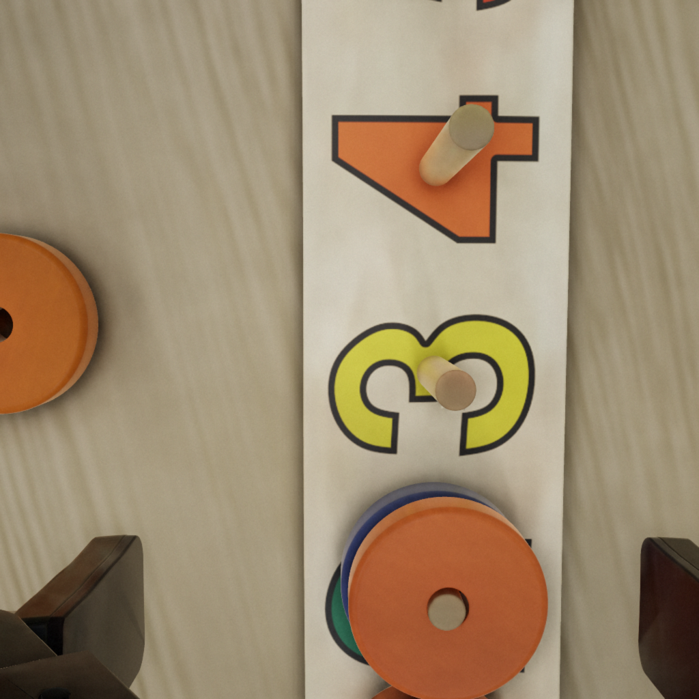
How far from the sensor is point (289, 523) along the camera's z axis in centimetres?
18.4

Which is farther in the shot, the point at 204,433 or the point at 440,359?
the point at 204,433

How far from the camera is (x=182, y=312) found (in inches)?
7.08

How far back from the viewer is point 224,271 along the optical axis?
179 millimetres

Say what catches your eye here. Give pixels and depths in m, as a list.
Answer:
- orange disc (500, 558): 0.150 m

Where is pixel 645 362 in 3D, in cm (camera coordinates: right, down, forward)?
(6.5, 0.3, 18.2)

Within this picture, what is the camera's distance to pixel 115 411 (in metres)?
0.181

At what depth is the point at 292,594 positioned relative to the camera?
0.606 feet

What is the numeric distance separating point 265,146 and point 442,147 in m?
0.056

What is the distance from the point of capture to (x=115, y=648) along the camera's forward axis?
0.388 ft

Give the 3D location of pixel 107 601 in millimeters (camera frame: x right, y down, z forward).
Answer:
(-33, 35, 114)

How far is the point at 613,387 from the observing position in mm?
182

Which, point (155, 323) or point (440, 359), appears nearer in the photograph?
point (440, 359)

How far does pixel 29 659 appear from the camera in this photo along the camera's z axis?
82 millimetres

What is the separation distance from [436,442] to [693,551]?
5.8cm

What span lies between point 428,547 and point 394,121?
0.270 ft

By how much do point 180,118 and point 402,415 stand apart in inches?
3.08
